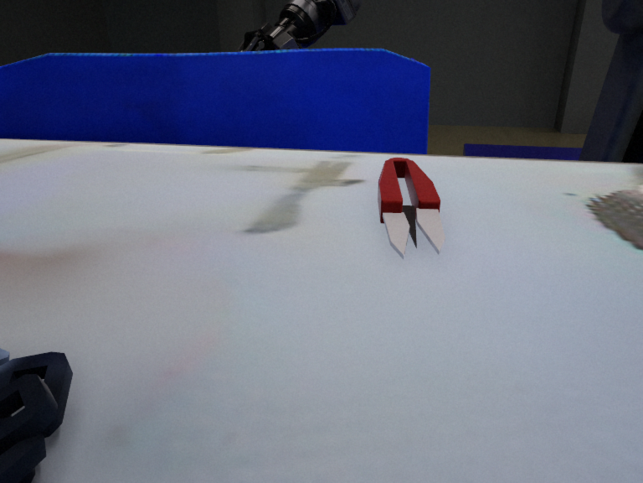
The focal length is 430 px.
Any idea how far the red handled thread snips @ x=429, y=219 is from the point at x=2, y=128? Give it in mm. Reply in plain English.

From the red handled thread snips @ x=429, y=219 to the point at x=2, y=128 it is 399 millimetres.

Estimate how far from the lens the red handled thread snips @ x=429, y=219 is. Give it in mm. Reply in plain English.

From the look of it, the red handled thread snips @ x=429, y=219 are 138 millimetres from the camera.

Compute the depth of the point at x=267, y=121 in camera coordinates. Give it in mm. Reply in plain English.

Along the camera's viewing axis, the point at x=267, y=121 is 377 millimetres out.

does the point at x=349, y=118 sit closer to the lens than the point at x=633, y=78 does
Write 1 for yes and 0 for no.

1

